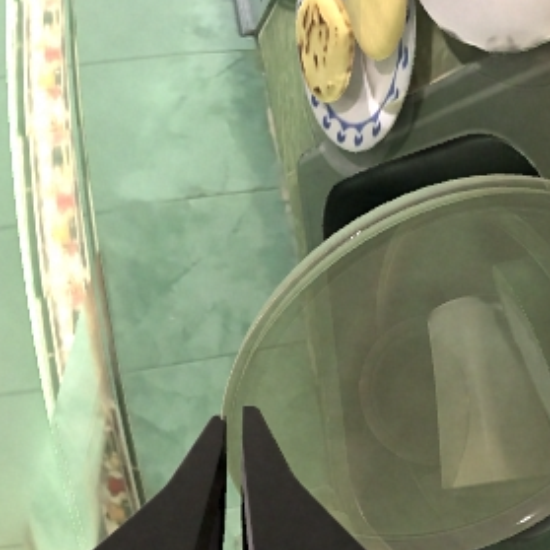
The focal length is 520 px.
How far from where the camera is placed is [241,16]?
0.657m

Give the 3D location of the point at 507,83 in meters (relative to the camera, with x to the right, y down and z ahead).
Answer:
(0.135, -0.108, 0.266)

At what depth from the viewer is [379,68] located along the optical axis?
393 millimetres

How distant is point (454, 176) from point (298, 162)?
18.7cm

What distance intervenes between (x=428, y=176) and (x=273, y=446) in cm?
46.0

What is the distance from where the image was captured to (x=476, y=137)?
306 millimetres

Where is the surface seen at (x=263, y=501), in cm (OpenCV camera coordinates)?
(-0.1, 3.2, 6.9)

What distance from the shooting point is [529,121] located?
0.257 metres

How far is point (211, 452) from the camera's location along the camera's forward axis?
3.57 inches

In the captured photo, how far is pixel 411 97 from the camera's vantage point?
0.363 meters

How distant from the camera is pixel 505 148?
357 mm

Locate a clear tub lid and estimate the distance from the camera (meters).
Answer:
[491, 300], 0.103 meters

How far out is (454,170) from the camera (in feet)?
1.549

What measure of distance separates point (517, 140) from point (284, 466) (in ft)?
0.842

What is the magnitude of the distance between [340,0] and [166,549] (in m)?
0.435
